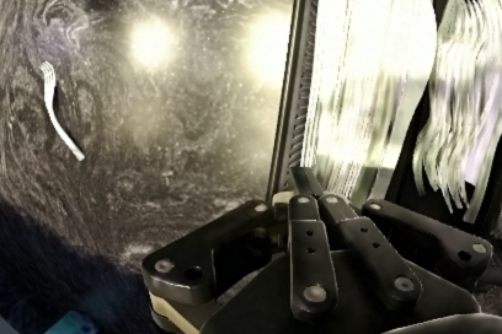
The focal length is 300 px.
For the TCP to aim directly at the white knife seen at column 428, row 50, the required in-plane correction is 9 cm right and 8 cm up.
Projected onto the approach axis, the distance from the fingertips to the knife seen at column 359, row 189 comes to 4 cm.
Relative to my fingers, the knife seen at column 359, row 189 is on my right.
From the fingertips, the distance to the point at column 49, row 36 comes to 37 cm.
Before approaching the point at column 115, row 204, the arm must first move 19 cm left and 10 cm down.
Measured along the approach axis, the fingertips are short of the point at column 115, row 204 by 15 cm.
